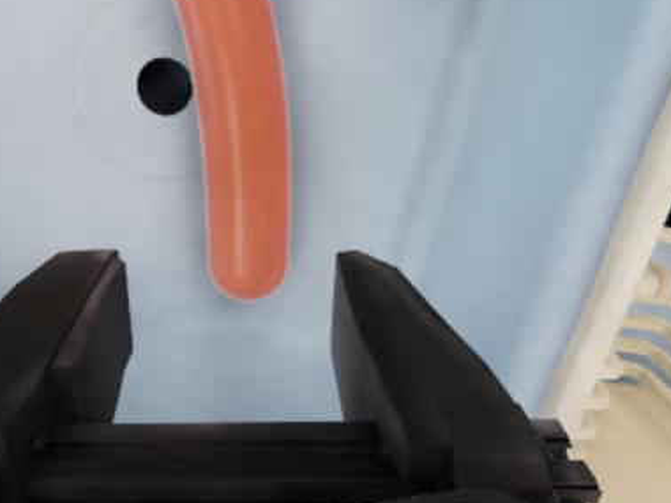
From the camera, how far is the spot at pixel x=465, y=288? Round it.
Around 16 cm.
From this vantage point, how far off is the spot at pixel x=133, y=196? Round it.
Around 16 cm.
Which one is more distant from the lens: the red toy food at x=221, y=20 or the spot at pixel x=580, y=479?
The red toy food at x=221, y=20.
